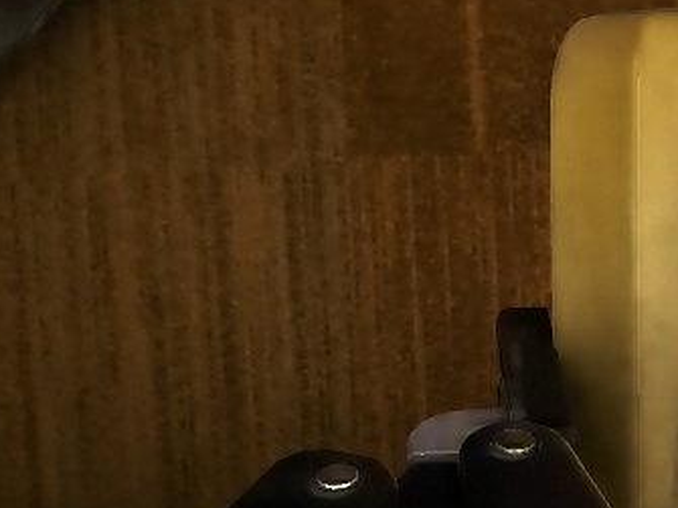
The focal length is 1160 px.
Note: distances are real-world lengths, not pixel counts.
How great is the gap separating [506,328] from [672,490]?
31 millimetres

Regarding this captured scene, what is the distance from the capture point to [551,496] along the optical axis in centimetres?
11.1

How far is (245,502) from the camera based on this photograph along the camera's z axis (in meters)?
0.114

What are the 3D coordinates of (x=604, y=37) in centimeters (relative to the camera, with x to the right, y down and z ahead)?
(3.2, -2.6, 13.6)

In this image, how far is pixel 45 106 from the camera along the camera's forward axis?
3.265ft

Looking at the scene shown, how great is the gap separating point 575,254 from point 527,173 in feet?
2.734

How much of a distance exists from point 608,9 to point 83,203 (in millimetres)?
472

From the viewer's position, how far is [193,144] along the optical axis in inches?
38.88

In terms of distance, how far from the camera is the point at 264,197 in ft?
3.243

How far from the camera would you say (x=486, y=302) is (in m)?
0.983

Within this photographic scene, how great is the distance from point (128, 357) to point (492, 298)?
0.317 m

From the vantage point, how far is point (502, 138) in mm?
960

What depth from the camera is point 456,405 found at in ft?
3.279

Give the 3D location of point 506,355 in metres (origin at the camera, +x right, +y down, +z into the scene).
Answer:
(0.021, 0.013, 0.148)

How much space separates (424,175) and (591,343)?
2.739 ft

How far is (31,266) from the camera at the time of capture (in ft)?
3.340

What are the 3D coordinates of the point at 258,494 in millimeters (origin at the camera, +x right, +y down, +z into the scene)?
(-8, 23, 115)
